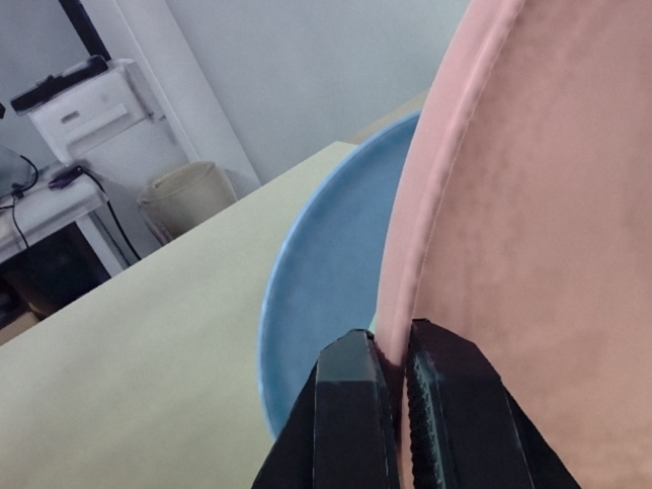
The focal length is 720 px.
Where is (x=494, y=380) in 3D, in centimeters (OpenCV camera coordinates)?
(1.7, 1.4, 7.3)

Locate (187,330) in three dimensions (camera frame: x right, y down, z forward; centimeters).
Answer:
(-12.7, 7.9, 66.7)

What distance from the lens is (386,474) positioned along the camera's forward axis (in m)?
0.063

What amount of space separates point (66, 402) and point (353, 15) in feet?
2.597

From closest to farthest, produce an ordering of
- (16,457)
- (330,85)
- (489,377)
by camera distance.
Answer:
(489,377)
(16,457)
(330,85)

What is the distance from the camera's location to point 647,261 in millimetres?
147

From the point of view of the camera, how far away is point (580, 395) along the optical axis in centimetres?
15.4

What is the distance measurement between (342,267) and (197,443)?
265mm

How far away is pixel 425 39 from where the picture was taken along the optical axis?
41.15 inches

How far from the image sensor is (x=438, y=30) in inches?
39.58

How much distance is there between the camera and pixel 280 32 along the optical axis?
1.472 m

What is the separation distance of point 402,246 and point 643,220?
0.251ft

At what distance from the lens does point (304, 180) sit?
884 millimetres

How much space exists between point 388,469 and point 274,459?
1.4 centimetres

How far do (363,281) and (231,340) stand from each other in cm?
33.4

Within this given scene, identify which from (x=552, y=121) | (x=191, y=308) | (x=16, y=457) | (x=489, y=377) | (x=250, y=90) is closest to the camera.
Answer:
(x=489, y=377)

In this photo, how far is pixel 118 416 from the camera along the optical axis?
1.922ft

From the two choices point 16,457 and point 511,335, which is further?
point 16,457

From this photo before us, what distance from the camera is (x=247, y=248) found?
2.542 ft

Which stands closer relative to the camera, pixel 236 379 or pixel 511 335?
pixel 511 335

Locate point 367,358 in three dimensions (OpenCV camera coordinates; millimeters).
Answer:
(5, 13, 85)

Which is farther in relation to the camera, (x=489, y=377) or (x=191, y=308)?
(x=191, y=308)

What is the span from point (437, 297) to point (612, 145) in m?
0.043
